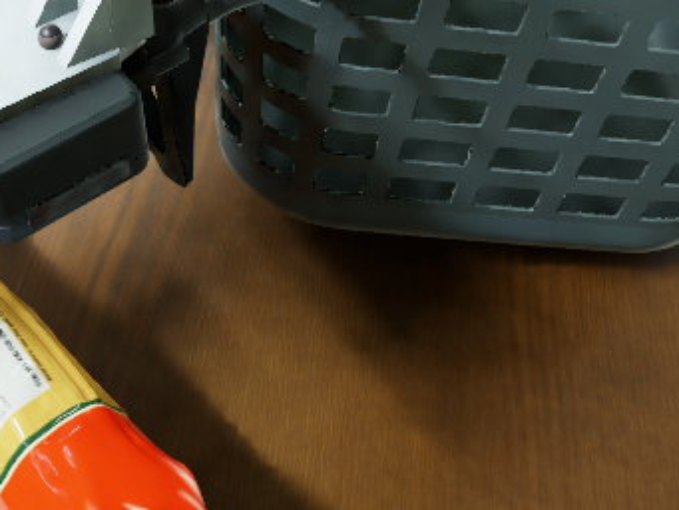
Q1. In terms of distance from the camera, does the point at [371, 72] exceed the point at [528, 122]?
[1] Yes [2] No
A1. 2

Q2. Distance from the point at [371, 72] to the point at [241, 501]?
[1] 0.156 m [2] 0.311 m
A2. 1

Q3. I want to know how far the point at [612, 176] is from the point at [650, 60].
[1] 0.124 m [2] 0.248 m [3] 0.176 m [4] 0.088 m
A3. 1

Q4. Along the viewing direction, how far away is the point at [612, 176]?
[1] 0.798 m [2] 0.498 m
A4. 2

